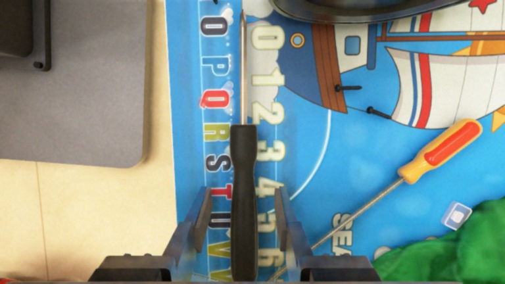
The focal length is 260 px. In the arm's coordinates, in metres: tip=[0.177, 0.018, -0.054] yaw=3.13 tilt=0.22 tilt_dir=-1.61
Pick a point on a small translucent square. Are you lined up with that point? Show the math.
Small translucent square: pixel (456, 221)
Where the gripper would land: (243, 190)
Error right in the image ≈ 0.154 m
Error up in the image ≈ -0.023 m
Image right, in the arm's axes = (cos(yaw), sin(yaw)) = (cos(3.13), sin(3.13)) = (-1.000, 0.012)
Image up, in the arm's axes = (-sin(yaw), cos(yaw)) = (-0.012, -1.000)
Move = error right × image right + error up × image up = 0.154 × (-1.000, 0.012) + (-0.023) × (-0.012, -1.000) = (-0.154, 0.025) m
Goal = tip + move = (0.177, 0.018) + (-0.154, 0.025) = (0.023, 0.043) m
Distance to move = √((-0.154)² + 0.025²) = 0.156 m
Lined up (within 0.02 m)? 0.156 ≥ 0.02, so no
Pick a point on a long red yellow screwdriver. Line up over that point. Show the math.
Long red yellow screwdriver: pixel (441, 147)
Where the gripper would land: (243, 190)
Error right in the image ≈ 0.131 m
Error up in the image ≈ 0.033 m
Image right, in the arm's axes = (cos(yaw), sin(yaw)) = (cos(3.13), sin(3.13)) = (-1.000, 0.012)
Image up, in the arm's axes = (-sin(yaw), cos(yaw)) = (-0.012, -1.000)
Move = error right × image right + error up × image up = 0.131 × (-1.000, 0.012) + 0.033 × (-0.012, -1.000) = (-0.131, -0.031) m
Goal = tip + move = (0.177, 0.018) + (-0.131, -0.031) = (0.046, -0.013) m
Distance to move = √((-0.131)² + (-0.031)²) = 0.135 m
Already lined up (within 0.02 m)? 0.135 ≥ 0.02, so no
